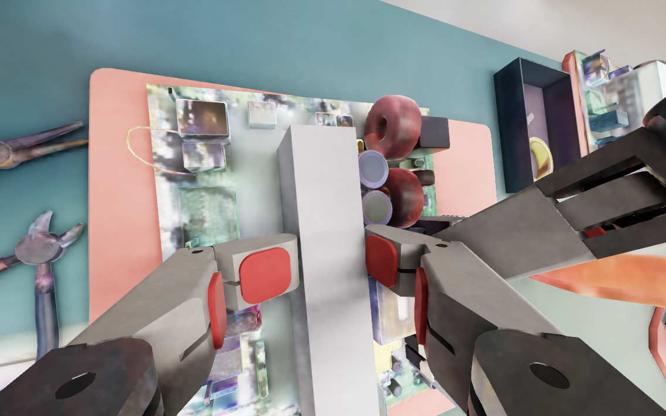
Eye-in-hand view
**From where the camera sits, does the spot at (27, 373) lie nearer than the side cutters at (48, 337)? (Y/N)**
Y

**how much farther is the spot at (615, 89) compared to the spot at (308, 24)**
around 23.3 cm

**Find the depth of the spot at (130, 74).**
around 17.4 cm

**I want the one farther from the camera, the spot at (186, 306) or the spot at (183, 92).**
the spot at (183, 92)

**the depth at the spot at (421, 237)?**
around 14.1 cm

